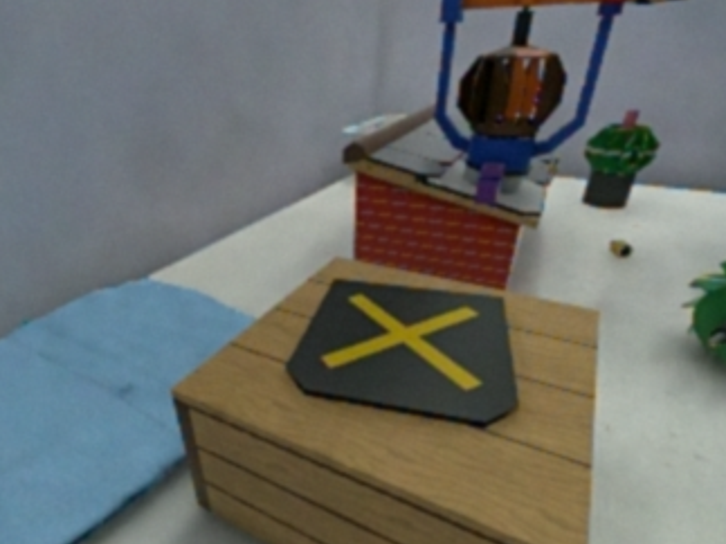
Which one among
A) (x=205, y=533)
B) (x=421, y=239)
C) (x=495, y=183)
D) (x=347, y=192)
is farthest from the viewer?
(x=347, y=192)

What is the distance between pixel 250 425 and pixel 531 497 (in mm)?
127

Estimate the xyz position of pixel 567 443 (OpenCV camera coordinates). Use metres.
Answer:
(0.089, 0.082, 0.211)

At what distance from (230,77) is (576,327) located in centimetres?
62.5

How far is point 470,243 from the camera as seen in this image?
50.8 centimetres

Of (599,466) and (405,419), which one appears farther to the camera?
(599,466)

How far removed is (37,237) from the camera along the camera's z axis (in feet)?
1.496

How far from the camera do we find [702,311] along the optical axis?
1.427 ft

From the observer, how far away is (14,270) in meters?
0.438

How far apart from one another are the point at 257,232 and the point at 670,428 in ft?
1.875

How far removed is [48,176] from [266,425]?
1.422ft

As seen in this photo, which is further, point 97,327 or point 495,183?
point 495,183

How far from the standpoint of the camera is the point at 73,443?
0.907ft

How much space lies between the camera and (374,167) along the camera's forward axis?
0.505 meters

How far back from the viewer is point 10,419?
0.289 m

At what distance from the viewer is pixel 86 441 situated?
0.279 metres

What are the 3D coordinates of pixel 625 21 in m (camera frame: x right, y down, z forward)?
(0.478, -0.461, 0.989)
